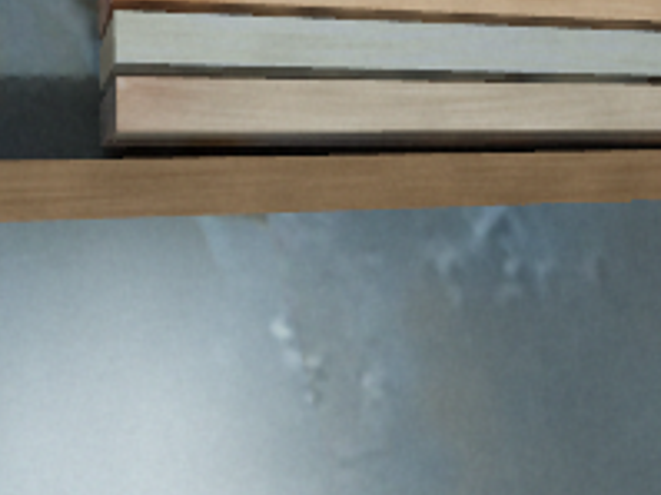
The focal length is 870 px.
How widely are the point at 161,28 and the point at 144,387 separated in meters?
0.120

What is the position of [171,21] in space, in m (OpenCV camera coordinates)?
(-0.039, -0.055, 0.208)

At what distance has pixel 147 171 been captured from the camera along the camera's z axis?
0.684 feet

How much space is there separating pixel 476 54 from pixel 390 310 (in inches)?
3.93

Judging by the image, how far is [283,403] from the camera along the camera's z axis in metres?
0.289

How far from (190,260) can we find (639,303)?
0.556 ft

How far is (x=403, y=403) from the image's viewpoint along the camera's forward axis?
30.3cm

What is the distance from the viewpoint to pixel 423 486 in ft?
1.008

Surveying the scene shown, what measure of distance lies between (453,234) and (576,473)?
0.102 metres

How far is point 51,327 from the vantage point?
26.3cm

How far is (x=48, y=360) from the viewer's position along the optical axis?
26.4cm

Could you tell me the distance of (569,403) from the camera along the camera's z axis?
0.324m

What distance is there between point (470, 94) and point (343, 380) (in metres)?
0.110

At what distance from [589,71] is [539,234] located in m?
0.083

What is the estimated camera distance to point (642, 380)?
33.3 centimetres

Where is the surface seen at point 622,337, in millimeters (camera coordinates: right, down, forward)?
(108, 33, 329)

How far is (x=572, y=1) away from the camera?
9.55 inches

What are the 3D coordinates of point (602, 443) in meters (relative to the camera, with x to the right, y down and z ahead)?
(0.100, 0.072, 0.329)
